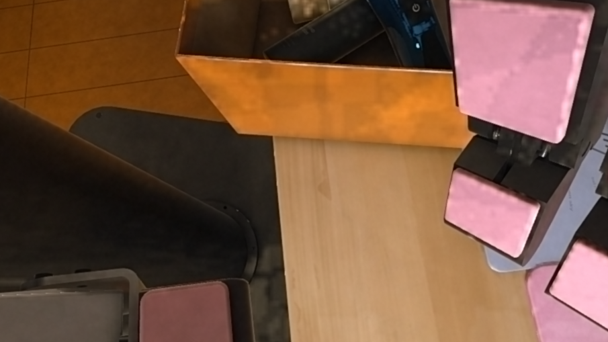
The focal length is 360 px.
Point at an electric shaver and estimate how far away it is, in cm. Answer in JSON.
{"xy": [413, 7], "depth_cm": 27.7}
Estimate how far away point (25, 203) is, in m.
0.208
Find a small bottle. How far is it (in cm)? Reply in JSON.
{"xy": [299, 2], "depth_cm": 33.4}
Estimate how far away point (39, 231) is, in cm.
21.9
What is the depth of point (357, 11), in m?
0.310
